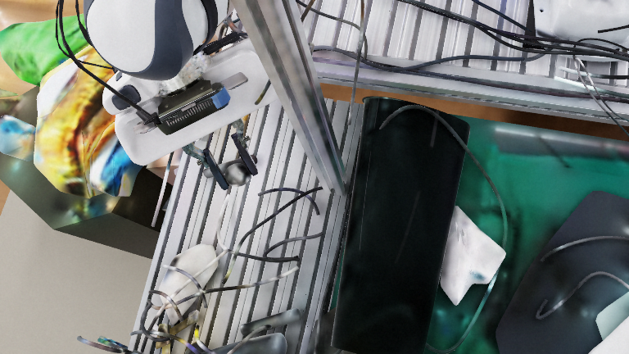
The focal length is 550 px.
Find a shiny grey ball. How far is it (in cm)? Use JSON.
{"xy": [233, 174], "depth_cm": 71.7}
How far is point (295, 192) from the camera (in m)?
0.833
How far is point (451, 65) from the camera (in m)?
0.802
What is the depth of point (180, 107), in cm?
60.2
